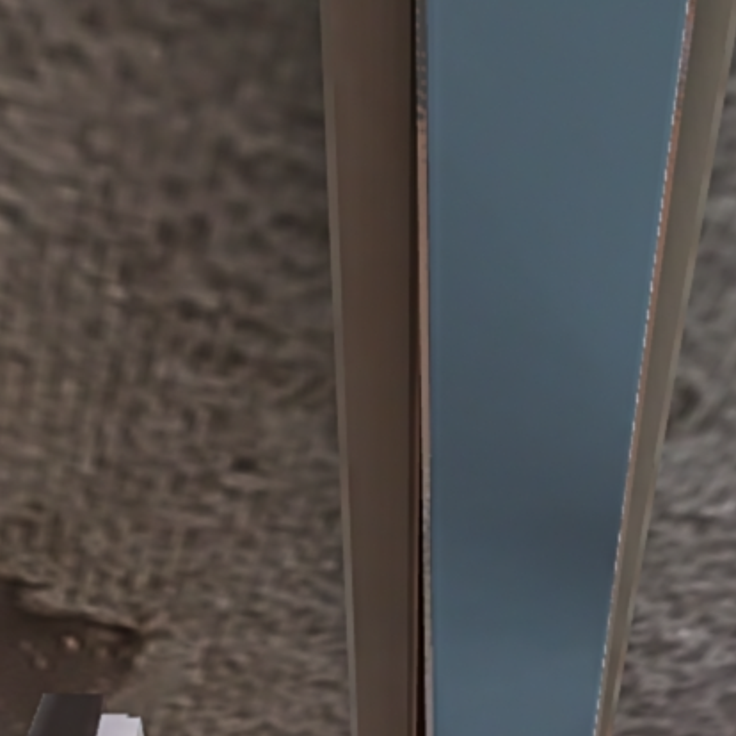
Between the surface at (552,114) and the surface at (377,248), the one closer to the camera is the surface at (552,114).
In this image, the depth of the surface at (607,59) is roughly 9.7 centimeters.
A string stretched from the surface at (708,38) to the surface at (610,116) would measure 2.2 centimeters.
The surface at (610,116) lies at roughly 10.0 centimeters from the camera.
